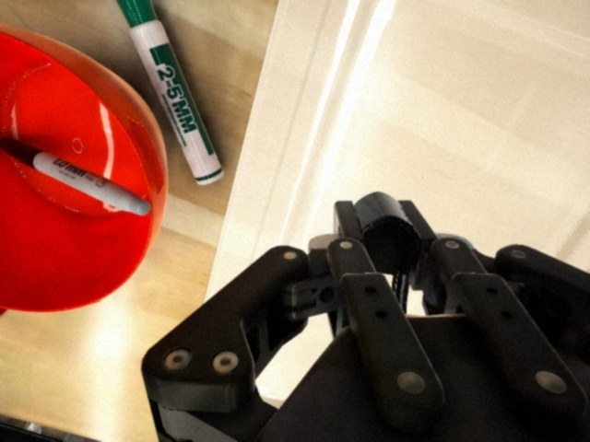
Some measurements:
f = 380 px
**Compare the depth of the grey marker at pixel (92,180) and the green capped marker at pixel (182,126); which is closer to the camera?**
The grey marker is the nearer one.

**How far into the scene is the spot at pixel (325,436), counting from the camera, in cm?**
Approximately 6.7 cm.

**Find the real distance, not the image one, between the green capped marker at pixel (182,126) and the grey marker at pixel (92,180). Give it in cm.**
Around 6.1 cm.

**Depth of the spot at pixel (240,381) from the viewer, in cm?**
Around 7.6 cm.

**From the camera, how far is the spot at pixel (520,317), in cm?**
The camera is 8.5 cm from the spot at pixel (520,317).

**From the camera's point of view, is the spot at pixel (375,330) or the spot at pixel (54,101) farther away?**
I'd go with the spot at pixel (54,101).

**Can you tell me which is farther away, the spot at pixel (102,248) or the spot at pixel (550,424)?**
The spot at pixel (102,248), I'd say.

